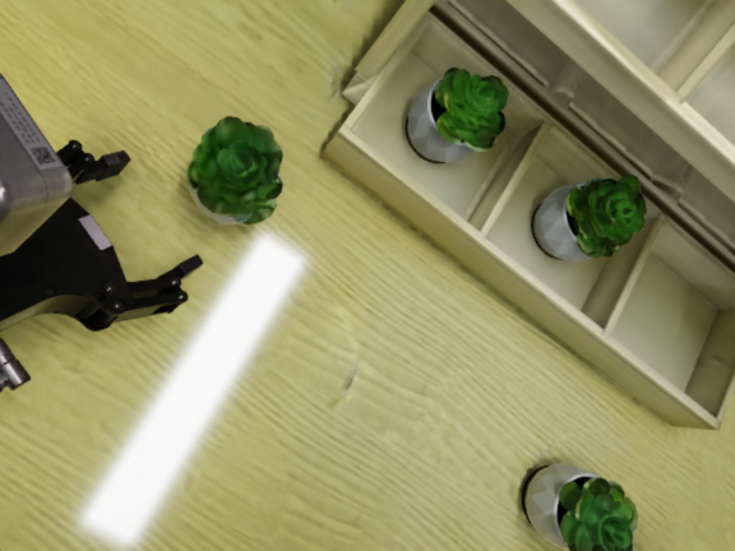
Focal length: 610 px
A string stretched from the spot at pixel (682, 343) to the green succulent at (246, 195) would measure 16.6 inches.
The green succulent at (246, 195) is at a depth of 15.4 inches.
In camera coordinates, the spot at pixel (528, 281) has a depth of 18.5 inches.
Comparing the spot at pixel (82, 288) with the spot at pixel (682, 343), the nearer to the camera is the spot at pixel (82, 288).
